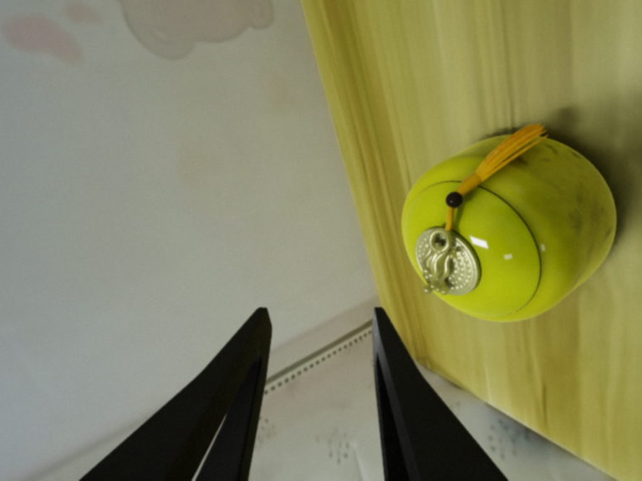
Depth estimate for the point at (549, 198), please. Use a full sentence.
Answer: In this image, the depth of the point at (549, 198) is roughly 140mm.
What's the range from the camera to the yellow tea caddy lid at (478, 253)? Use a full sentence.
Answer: From where the picture was taken, the yellow tea caddy lid at (478, 253) is about 158mm away.
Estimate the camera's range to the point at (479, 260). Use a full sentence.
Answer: The z-distance from the camera to the point at (479, 260) is 159mm.
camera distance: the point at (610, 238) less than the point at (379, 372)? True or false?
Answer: False.
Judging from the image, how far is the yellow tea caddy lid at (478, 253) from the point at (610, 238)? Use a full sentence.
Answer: In the real scene, the yellow tea caddy lid at (478, 253) and the point at (610, 238) are separated by 86mm, point to point.
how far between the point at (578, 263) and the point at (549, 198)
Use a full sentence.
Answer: From the point at (578, 263) to the point at (549, 198) it is 41mm.
